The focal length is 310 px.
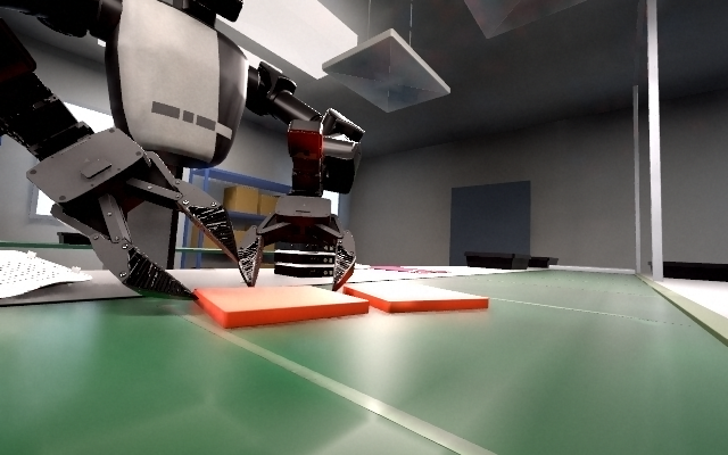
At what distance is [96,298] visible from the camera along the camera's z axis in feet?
0.998

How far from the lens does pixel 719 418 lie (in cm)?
12.9

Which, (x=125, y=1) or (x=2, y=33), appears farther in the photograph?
(x=125, y=1)

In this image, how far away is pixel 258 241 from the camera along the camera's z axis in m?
0.407

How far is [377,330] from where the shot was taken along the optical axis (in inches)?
9.61

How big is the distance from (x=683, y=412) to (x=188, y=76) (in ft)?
2.917

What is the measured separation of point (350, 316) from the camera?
0.290m

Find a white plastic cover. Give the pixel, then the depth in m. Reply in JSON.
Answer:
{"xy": [17, 264], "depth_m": 0.341}

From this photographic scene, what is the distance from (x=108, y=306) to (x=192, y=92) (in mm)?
599

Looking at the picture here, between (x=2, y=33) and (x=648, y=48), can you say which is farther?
(x=648, y=48)

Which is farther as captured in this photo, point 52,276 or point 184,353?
point 52,276

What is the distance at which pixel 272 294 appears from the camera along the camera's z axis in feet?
1.041

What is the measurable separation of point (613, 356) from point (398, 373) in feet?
0.516

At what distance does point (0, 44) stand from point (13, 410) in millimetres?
248

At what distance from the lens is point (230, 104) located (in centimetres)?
79.2

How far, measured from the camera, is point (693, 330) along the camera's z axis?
12.11 inches

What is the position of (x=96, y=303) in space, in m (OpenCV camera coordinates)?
(-0.254, 0.072, 0.293)

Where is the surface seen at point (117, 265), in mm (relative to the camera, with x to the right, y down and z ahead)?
(-203, 31, 254)
